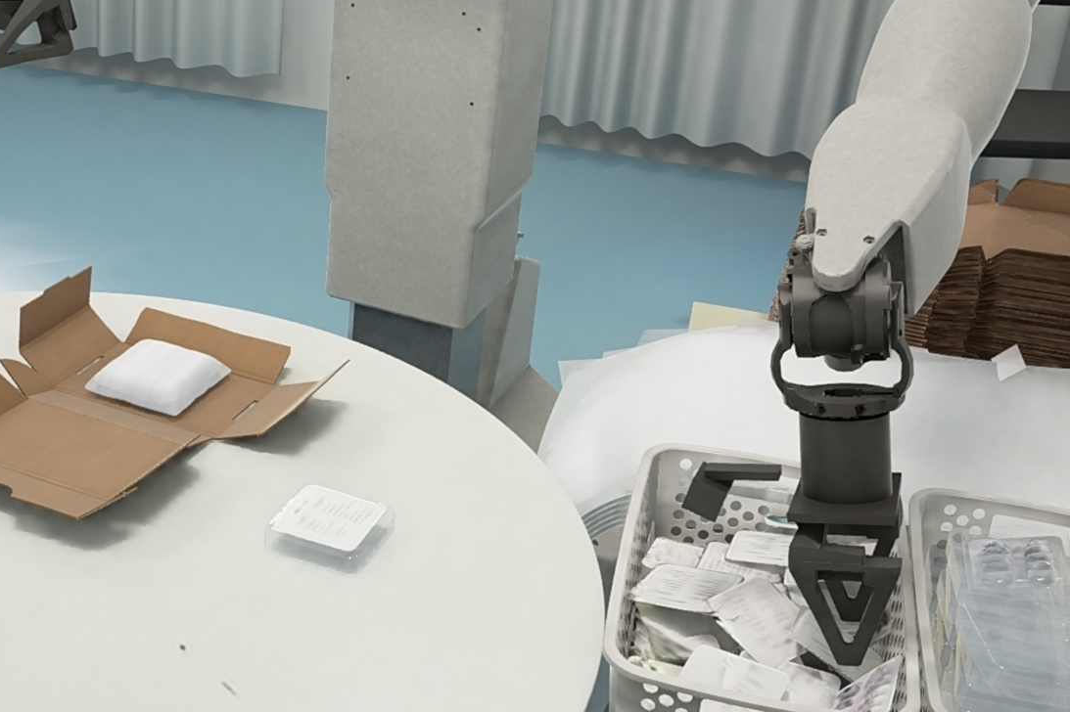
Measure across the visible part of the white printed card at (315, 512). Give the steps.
True size ~ 6.4 cm
Endpoints: (286, 504), (370, 529)
Apparent size = sqrt((370 - 286)**2 + (529 - 504)**2) = 88 px
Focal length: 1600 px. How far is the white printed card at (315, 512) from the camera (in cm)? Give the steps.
Distance from the camera = focal length * true size / apparent size = 1600 * 6.4 / 88 = 116.4 cm
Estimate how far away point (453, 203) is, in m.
1.63
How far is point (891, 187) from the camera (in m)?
1.02
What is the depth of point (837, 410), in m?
1.00
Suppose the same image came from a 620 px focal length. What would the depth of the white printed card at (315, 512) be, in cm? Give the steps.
Distance from the camera = focal length * true size / apparent size = 620 * 6.4 / 88 = 45.1 cm
